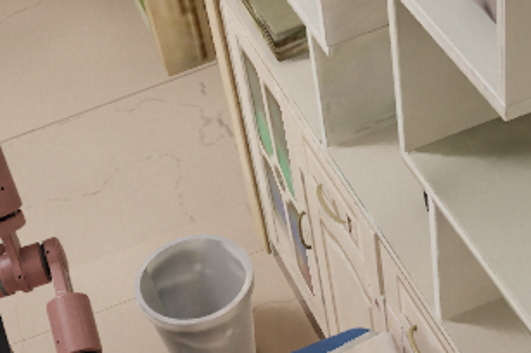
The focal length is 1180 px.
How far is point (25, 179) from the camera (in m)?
3.40
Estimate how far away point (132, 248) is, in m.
3.12
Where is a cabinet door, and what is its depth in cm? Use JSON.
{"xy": [267, 111], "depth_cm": 241.6}
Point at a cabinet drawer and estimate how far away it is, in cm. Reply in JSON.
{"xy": [426, 348], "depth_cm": 186.8}
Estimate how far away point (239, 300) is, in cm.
254.8
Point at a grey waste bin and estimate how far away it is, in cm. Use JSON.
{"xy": [196, 331], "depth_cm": 254.7}
